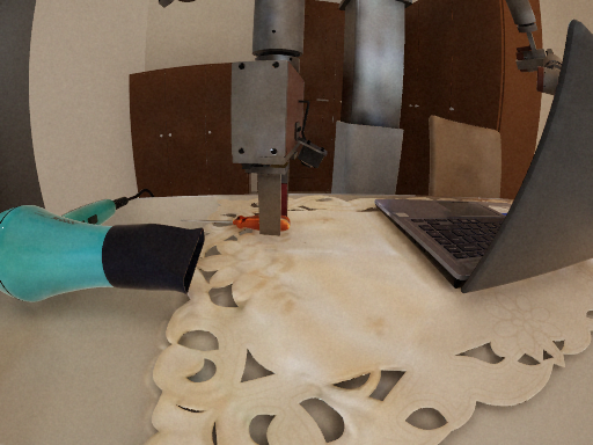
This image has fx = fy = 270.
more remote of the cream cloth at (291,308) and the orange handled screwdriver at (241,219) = orange handled screwdriver
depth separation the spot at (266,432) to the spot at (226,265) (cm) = 13.6
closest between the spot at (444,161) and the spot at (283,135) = spot at (283,135)
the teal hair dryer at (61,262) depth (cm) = 14.2
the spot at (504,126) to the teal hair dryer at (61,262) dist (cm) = 183.5
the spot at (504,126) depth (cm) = 116.9
